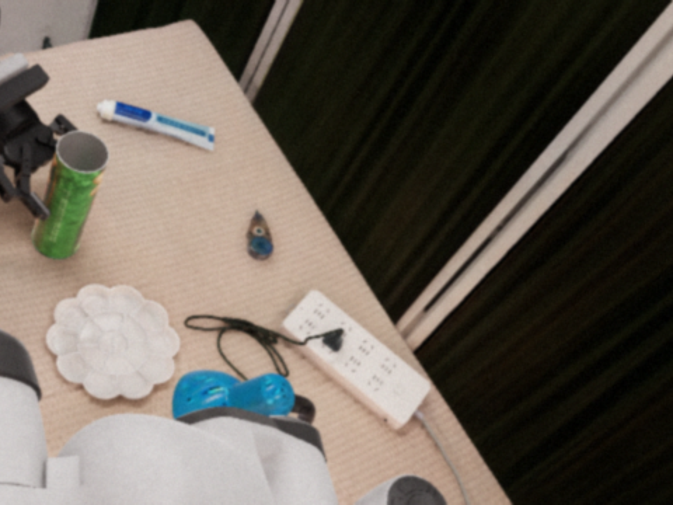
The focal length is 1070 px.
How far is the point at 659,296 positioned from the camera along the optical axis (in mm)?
1491

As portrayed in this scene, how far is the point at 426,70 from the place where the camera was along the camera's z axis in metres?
1.652

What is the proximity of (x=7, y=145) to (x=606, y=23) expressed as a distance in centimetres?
79.2

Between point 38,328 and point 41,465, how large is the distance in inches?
33.68

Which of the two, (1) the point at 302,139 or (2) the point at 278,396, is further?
(1) the point at 302,139

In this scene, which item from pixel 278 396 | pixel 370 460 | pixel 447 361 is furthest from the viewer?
pixel 447 361

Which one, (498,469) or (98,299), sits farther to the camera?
(498,469)

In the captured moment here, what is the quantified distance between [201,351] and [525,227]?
1.674 feet

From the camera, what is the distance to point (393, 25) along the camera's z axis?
5.498ft

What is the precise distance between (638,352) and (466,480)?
0.309 m

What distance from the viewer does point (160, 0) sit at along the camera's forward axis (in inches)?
83.50

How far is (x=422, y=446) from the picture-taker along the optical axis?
155.2 centimetres

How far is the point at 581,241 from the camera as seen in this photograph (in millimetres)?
1547

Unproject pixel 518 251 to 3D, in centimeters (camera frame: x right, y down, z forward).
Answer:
(27.6, -0.1, 163.9)

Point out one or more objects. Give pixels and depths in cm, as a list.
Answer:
- white power strip (363,352): 156.7 cm
- black lamp power cord (237,321): 154.2 cm
- green chips can (52,233): 144.4 cm
- white flower shaped tray (118,333): 146.2 cm

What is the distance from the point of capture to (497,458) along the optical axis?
1.868 m

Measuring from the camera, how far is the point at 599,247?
152.9cm

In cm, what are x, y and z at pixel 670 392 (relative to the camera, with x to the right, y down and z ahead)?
(47.7, 19.9, 154.4)
